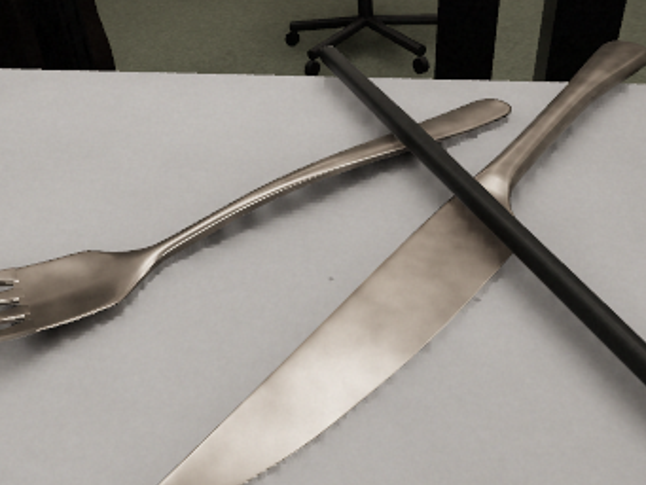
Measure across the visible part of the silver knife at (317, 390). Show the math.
True size ~ 1.5 cm
Edge pixels: (286, 358), (342, 415)
Size in the image = sqrt((342 - 286)**2 + (415 - 358)**2) = 80 px
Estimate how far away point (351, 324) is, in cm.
11.6
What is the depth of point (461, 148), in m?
0.176
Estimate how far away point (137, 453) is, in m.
0.100
